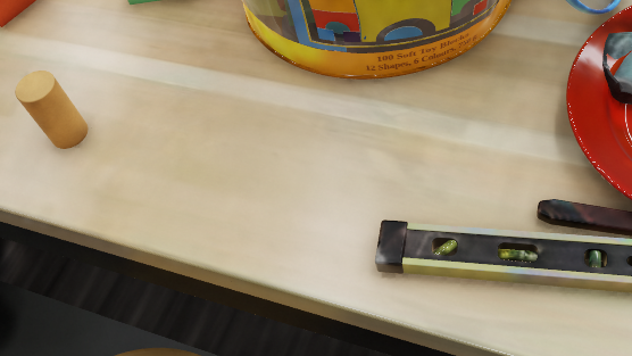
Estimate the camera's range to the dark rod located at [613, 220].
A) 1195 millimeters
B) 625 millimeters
B
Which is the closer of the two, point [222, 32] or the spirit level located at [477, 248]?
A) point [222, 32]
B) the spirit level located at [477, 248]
B
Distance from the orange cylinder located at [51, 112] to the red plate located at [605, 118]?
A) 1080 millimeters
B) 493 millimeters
B
